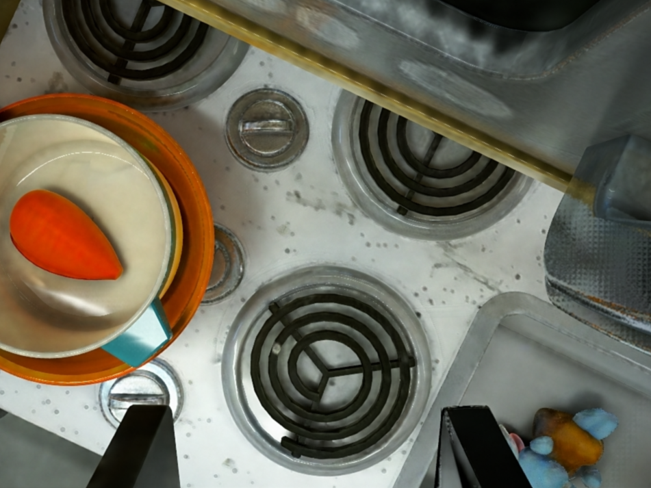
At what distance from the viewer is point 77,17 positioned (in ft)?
1.221

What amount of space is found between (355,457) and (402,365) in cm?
6.7

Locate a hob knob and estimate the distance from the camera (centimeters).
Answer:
(263, 119), 37.1 centimeters

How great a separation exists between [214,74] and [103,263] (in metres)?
0.135

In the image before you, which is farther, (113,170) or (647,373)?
(647,373)

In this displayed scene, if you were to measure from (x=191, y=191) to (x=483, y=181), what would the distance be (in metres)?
0.178

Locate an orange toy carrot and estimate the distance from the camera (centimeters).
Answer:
(57,241), 33.1 centimeters

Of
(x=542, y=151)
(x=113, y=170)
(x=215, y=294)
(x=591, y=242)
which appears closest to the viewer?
(x=591, y=242)

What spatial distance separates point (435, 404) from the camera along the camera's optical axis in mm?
388

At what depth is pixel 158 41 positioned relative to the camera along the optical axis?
0.374 m

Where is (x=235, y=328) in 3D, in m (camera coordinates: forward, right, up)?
(0.374, -0.057, -0.053)

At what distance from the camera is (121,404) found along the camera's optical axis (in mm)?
363

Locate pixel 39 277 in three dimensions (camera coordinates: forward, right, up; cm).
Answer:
(35.3, -17.2, -2.0)

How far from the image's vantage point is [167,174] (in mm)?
356

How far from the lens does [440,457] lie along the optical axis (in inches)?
3.92

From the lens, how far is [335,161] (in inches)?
14.94

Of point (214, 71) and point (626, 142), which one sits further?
point (214, 71)

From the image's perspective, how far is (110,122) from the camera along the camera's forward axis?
0.339m

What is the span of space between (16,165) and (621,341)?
1.138ft
